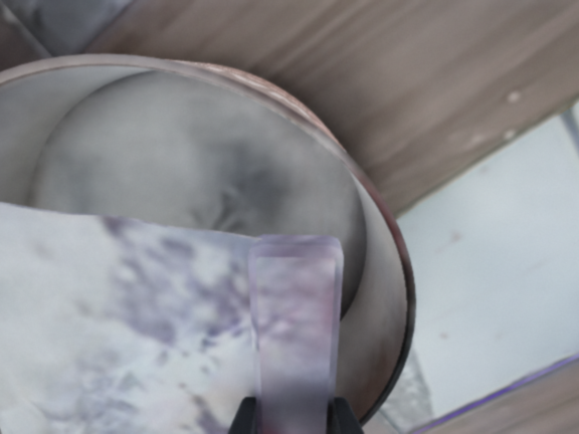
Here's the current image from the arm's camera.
### What distance is the spot at pixel x=559, y=38 from the camera at?
161 mm

### The spot at pixel x=75, y=139 is how far from the camera?
160 mm

### Which of the spot at pixel x=474, y=186 and the spot at pixel x=181, y=18 is at the greater distance from the camera?
The spot at pixel x=474, y=186

### Need depth of the spot at pixel x=23, y=116 from the camera.
129 mm

### Q: distance between the spot at pixel x=125, y=368 and the spot at pixel x=474, y=186?
176 mm

### The spot at pixel x=125, y=368 is how far from the camera?
95 mm

